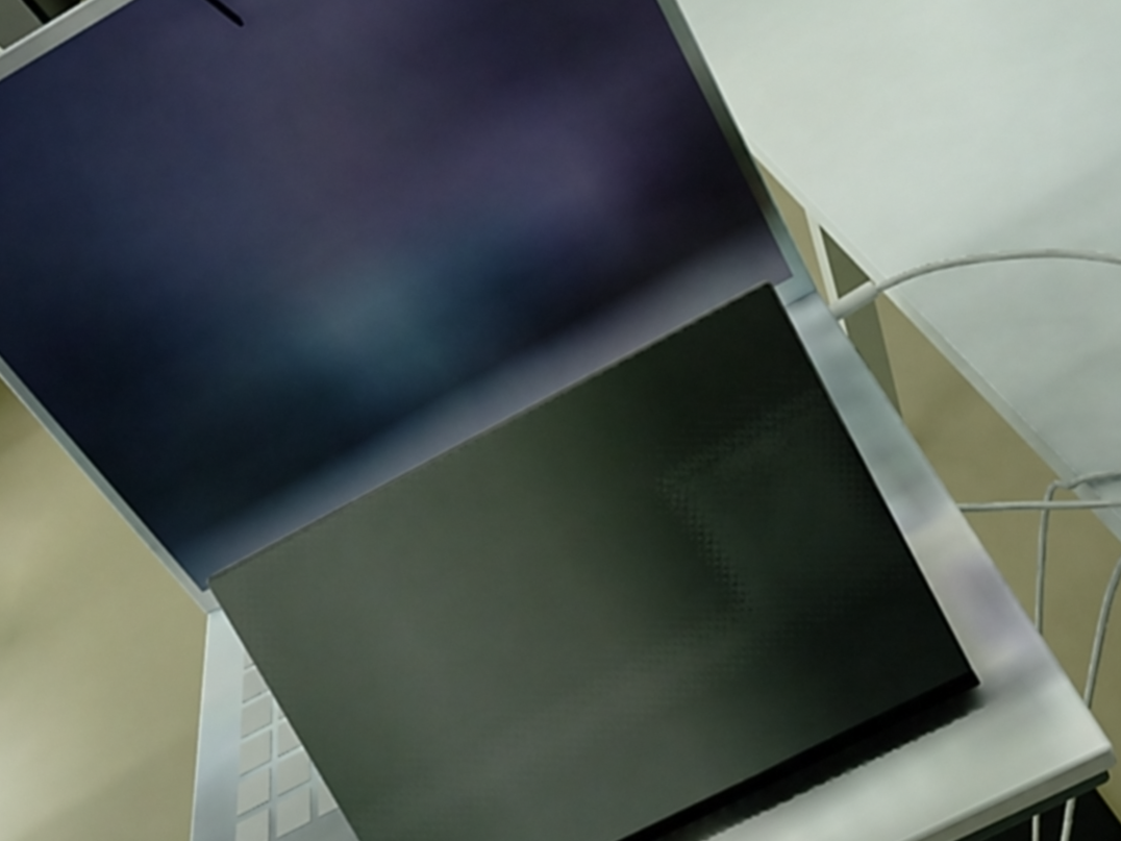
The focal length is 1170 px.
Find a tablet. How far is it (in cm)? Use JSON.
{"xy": [569, 560], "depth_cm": 34.8}
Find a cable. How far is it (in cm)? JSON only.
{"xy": [1028, 252], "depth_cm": 48.3}
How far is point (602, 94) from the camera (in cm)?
46.6
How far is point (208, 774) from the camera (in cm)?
47.5
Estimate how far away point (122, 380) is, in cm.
49.4
